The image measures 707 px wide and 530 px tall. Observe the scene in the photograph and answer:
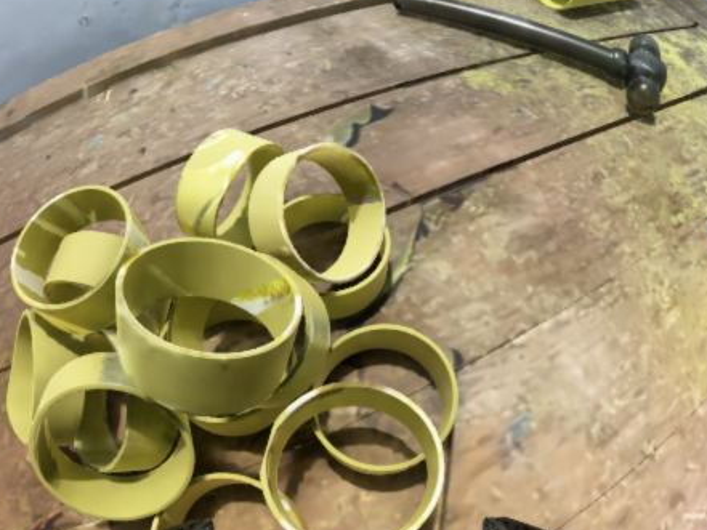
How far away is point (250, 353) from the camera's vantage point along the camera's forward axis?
0.345ft

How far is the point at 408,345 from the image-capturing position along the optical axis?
0.549 ft

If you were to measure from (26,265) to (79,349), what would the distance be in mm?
38

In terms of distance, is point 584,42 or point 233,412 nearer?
point 233,412

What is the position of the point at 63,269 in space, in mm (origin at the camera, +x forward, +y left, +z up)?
(140, 103, -2)

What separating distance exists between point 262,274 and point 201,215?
0.145 ft

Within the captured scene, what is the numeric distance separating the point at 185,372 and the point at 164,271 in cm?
4.5

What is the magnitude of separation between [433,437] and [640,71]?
0.282m

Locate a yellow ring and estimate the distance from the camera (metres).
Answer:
(436, 469), 0.120 metres

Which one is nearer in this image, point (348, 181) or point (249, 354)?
point (249, 354)

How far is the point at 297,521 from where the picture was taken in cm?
12.7

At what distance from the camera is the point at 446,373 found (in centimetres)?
15.3

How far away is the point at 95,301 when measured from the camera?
0.421ft

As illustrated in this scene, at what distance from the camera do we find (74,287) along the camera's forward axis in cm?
17.1

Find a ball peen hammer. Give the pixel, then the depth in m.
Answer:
(643, 79), 0.240 m

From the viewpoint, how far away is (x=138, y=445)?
0.127 m

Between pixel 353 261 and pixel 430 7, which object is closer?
pixel 353 261

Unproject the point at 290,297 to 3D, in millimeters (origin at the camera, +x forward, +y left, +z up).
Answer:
(131, 18, -9)

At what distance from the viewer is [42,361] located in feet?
0.419
